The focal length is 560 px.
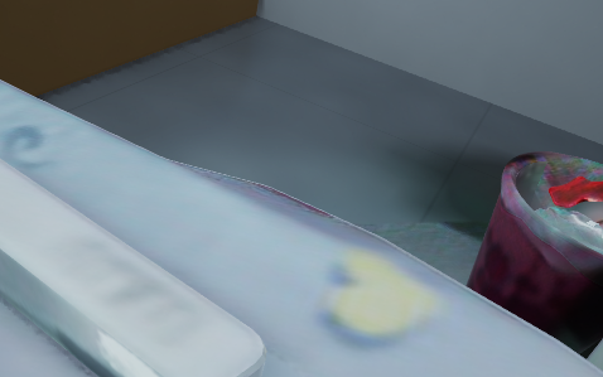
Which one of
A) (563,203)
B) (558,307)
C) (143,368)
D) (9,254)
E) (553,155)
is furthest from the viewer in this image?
(553,155)

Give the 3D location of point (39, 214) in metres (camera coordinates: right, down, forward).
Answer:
(-0.090, 0.009, 0.191)

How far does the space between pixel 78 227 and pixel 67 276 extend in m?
0.025

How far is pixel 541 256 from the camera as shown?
786 mm

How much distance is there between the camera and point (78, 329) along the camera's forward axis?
0.163 metres

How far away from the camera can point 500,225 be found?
86.0 cm

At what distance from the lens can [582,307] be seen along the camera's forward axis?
2.588ft

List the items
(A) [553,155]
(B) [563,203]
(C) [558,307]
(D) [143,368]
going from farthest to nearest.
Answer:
(A) [553,155] > (B) [563,203] > (C) [558,307] > (D) [143,368]

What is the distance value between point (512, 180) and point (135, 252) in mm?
760

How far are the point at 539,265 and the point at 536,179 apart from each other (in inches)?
8.48

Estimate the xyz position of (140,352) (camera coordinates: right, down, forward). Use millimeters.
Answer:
(-45, 45, 152)

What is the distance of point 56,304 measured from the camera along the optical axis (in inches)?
6.50

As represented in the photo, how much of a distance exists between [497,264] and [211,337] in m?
0.780

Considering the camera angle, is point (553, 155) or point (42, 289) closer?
point (42, 289)

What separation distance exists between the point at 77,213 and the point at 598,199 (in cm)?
84.4

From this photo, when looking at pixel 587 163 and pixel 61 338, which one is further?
pixel 587 163

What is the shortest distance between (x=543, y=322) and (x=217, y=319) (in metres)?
0.784

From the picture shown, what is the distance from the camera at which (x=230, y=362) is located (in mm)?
157

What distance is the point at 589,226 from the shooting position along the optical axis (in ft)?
2.954

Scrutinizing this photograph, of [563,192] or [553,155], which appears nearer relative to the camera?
[563,192]

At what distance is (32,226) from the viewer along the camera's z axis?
0.605ft

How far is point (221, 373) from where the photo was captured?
0.153 metres

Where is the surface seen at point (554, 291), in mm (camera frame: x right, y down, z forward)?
(359, 148, 795)
